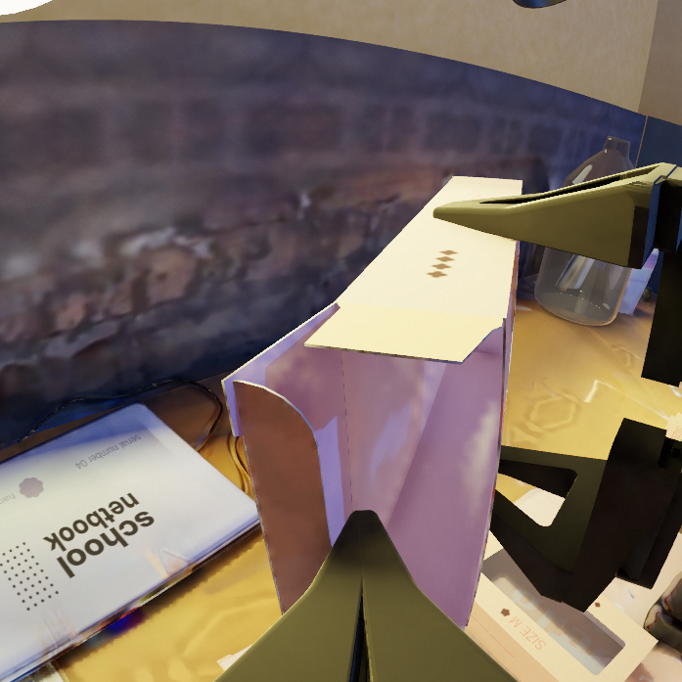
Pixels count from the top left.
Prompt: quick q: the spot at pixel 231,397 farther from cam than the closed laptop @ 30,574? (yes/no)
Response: no

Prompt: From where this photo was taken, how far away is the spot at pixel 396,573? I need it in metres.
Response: about 0.074 metres

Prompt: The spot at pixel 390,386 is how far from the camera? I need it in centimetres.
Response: about 15.7 centimetres

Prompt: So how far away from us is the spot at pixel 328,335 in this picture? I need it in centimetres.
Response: about 9.0 centimetres

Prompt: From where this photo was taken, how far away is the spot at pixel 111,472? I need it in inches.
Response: about 18.2 inches

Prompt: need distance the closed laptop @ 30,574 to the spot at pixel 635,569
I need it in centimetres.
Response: about 40.9 centimetres

